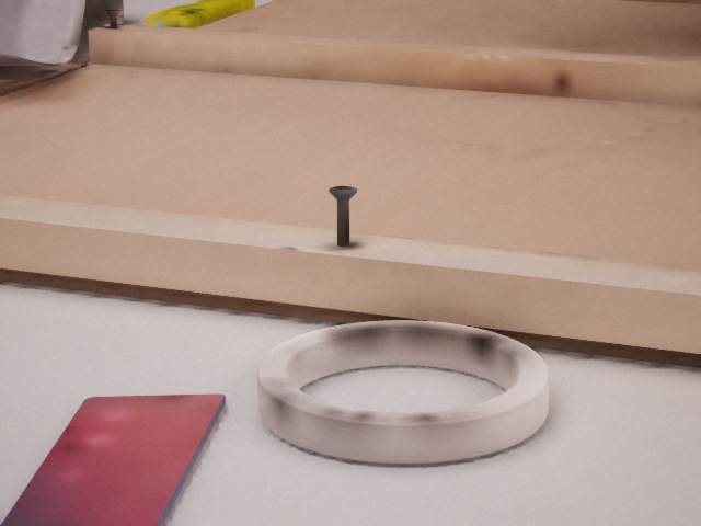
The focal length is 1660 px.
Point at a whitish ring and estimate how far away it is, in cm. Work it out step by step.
Pixel: (311, 363)
Edges: (257, 391), (548, 391)
Size in the image = 548 − 257 = 291 px
Physical size ≈ 6.1 cm
Depth = focal length × physical size ÷ size in the image = 1660 × 6.1 ÷ 291 = 34.8 cm
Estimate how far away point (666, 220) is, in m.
0.488
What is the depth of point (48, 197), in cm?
51.7
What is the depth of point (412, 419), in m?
0.333
